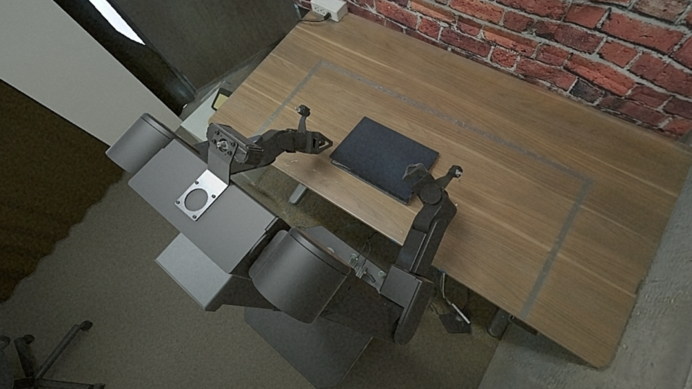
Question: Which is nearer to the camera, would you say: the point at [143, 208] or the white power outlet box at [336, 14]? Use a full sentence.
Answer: Between the point at [143, 208] and the white power outlet box at [336, 14], the lens is nearest to the white power outlet box at [336, 14].

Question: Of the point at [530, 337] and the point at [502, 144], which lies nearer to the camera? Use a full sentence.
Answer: Checking the point at [530, 337] against the point at [502, 144], the one with less depth is the point at [502, 144].

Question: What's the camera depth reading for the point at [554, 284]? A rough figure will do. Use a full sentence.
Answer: Along the camera's viewing axis, the point at [554, 284] is 32 in out.

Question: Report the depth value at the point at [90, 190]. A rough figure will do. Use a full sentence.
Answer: The range from the camera to the point at [90, 190] is 85 in.

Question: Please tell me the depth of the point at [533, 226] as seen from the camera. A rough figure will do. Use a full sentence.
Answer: Measured from the camera, the point at [533, 226] is 35 in away.

